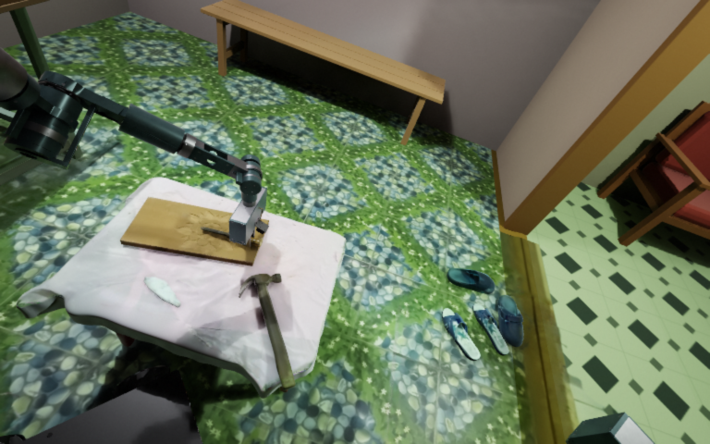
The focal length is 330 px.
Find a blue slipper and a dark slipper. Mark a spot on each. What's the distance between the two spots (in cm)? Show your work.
Blue slipper: pixel (489, 326), depth ≈ 159.4 cm
Dark slipper: pixel (453, 276), depth ≈ 174.1 cm
Offset across the image ≈ 25.5 cm
Depth offset = 174.1 − 159.4 = 14.7 cm
Distance = √(offset across the image² + depth offset²) = √(25.5² + 14.7²) = 29.4 cm
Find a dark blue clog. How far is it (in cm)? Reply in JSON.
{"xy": [508, 327], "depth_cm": 156.6}
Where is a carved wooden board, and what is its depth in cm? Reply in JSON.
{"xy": [162, 228], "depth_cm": 94.5}
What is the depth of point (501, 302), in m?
1.707
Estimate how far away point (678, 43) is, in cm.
133.1
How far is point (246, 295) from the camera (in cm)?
89.9
